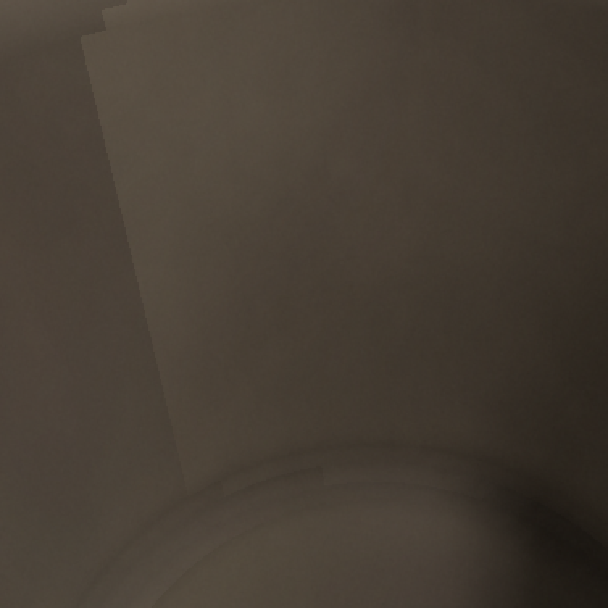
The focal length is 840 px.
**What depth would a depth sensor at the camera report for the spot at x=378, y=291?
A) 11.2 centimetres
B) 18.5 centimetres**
A

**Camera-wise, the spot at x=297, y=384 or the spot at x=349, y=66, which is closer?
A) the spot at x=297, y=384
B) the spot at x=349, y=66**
B

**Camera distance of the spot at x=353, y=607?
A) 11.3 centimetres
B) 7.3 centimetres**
A

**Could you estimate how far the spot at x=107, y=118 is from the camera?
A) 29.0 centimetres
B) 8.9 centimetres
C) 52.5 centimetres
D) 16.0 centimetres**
B

